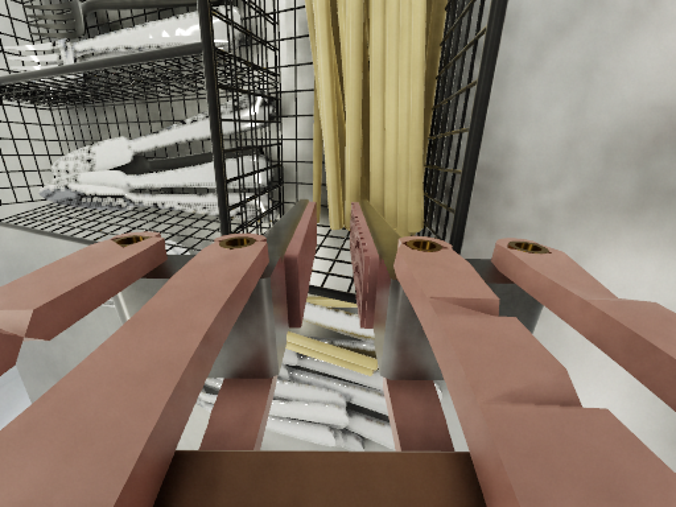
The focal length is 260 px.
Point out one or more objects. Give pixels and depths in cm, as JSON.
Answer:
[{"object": "silver knife", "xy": [176, 180], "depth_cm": 16.3}, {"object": "black wire cutlery basket", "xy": [155, 56], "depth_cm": 10.2}, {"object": "tan chopstick", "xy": [405, 29], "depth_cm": 9.5}, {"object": "silver utensil", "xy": [303, 429], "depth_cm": 18.4}]

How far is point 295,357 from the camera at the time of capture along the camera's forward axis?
0.17 metres

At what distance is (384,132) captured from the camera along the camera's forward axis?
0.10 metres

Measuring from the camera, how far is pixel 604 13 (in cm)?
9.1

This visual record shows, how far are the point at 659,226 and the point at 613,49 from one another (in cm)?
6.8

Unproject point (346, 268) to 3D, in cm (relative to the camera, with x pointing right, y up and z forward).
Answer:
(0.5, -0.9, 15.5)

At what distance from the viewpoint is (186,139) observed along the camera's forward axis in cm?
15.8

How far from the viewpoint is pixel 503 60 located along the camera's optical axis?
0.341 ft

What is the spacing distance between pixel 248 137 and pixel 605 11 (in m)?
0.16

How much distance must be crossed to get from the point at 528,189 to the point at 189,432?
1.179 ft

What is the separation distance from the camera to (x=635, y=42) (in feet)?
0.30

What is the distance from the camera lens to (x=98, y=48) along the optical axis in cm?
15.2

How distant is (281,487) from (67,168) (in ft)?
0.96

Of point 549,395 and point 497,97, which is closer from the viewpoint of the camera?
point 549,395

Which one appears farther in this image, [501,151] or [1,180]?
[1,180]

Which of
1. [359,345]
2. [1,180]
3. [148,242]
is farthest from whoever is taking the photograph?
[1,180]

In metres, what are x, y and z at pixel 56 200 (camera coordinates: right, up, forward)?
(-0.225, 0.043, 0.208)

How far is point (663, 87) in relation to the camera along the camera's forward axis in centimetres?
9.1
